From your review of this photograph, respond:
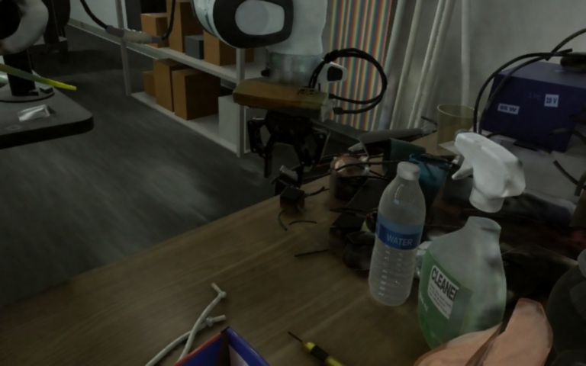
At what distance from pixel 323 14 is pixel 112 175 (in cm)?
180.7

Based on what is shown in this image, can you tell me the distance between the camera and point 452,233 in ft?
1.630

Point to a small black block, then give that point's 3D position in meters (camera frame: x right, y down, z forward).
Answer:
(290, 203), at (-0.005, 0.036, 0.789)

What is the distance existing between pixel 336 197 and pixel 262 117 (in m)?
1.719

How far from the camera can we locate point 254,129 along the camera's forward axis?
2.443ft

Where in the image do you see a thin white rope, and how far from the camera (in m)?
[204,313], 0.548 m

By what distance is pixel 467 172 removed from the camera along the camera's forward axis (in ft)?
1.599

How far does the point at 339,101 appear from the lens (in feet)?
8.379

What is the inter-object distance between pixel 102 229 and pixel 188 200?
38.9cm

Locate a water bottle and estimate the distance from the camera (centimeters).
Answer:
(395,229), 53.9 centimeters

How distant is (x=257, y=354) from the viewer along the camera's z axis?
234mm

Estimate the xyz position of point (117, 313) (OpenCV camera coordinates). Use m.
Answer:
(-0.224, 0.167, 0.560)

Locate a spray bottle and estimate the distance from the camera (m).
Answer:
[468,284], 0.463 m

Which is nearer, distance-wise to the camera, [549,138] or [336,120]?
[549,138]

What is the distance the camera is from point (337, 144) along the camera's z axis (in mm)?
2705

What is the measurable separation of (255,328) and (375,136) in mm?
919

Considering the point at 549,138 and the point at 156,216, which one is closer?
the point at 549,138

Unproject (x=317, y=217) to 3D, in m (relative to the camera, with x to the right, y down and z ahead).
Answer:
(0.044, 0.063, 0.794)

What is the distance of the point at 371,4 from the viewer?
221.6cm

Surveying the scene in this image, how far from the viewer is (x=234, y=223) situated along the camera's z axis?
29.96 inches

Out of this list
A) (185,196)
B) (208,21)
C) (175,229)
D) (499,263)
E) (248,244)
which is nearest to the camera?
(499,263)
